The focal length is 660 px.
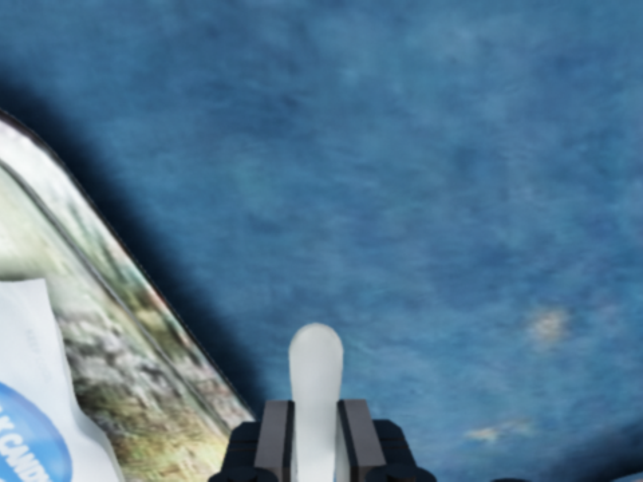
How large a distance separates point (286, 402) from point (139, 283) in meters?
0.064

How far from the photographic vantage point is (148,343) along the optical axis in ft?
0.765

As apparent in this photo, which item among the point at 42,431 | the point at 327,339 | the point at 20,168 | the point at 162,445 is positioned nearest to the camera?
the point at 327,339

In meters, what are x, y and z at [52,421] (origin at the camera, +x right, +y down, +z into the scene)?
(-0.093, 0.062, 0.229)

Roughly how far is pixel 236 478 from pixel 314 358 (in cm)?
4.0

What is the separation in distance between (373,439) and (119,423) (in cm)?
16.4

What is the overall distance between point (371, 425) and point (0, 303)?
0.434ft

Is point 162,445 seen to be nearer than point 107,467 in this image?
No

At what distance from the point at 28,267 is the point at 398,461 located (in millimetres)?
138

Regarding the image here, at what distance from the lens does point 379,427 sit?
14.5 centimetres

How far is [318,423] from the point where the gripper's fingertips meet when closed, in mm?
7

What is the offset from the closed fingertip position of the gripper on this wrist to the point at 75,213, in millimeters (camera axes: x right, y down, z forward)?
(-63, -55, 25)

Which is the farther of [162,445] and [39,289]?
[162,445]

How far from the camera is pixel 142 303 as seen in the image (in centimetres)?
19.5

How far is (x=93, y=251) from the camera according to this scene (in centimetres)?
18.2

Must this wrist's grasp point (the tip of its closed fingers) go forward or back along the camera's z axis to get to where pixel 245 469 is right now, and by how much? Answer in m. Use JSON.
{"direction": "back", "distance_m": 0.037}

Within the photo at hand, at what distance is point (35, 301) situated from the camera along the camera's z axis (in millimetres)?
206

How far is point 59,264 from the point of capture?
0.209 metres

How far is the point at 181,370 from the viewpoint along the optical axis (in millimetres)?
214

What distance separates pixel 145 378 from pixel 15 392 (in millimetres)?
45

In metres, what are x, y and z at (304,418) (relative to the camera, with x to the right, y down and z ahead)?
(-0.004, 0.041, 0.152)

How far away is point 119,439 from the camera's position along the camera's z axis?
0.269 meters

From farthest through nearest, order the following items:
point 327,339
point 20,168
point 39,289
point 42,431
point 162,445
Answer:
point 162,445 → point 42,431 → point 39,289 → point 20,168 → point 327,339

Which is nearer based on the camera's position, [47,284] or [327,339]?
[327,339]

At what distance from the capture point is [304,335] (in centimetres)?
14.0

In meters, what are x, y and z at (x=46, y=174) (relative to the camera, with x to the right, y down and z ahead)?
(-0.069, -0.017, 0.166)

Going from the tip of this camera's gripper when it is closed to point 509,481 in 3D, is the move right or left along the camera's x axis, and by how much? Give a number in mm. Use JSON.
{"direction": "right", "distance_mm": 31}
